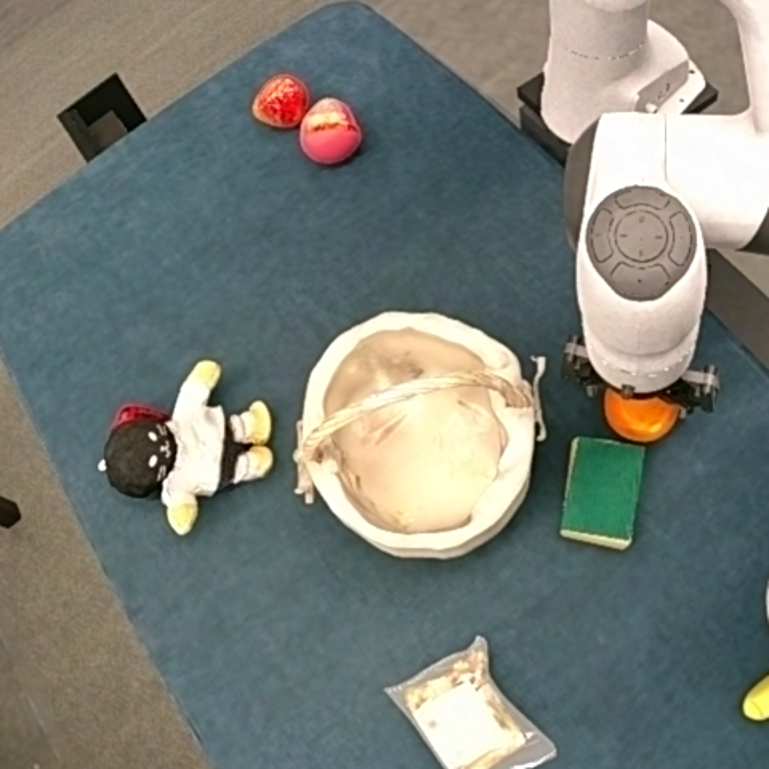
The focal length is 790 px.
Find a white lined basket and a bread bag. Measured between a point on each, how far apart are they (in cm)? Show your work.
White lined basket: pixel (447, 481), depth ≈ 77.5 cm
Bread bag: pixel (487, 742), depth ≈ 65.1 cm
Difference in the image plane ≈ 22.6 cm
Depth difference = 77.5 - 65.1 = 12.4 cm
Straight-line distance = √(difference in the image plane² + depth difference²) = √(22.6² + 12.4²) = 25.8 cm
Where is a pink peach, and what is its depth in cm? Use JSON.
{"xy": [322, 127], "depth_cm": 93.2}
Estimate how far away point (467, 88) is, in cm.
99.4
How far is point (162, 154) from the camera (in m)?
1.065
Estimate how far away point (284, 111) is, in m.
0.991
